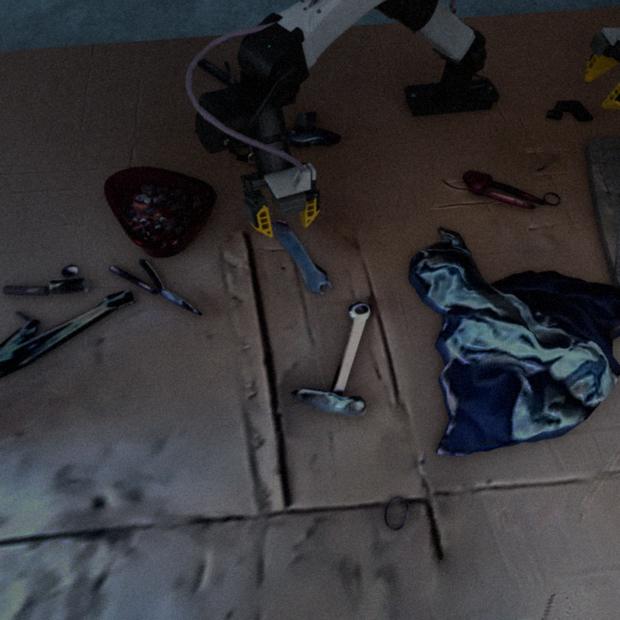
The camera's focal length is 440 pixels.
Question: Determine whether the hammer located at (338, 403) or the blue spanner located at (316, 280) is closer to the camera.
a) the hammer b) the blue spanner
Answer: a

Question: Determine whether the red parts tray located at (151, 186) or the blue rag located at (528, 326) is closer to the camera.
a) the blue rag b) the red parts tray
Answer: a

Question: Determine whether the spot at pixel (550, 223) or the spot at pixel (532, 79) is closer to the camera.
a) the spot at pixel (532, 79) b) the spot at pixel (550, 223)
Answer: b

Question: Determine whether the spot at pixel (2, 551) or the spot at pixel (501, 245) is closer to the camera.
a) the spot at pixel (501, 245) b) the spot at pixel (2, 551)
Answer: b

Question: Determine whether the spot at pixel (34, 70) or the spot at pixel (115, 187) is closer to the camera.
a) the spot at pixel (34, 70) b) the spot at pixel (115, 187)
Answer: b

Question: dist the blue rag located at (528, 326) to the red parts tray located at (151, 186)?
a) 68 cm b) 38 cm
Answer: a

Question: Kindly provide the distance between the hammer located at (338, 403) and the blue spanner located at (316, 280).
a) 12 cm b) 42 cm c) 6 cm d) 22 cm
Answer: d

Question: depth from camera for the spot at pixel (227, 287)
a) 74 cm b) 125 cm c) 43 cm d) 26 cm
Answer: a

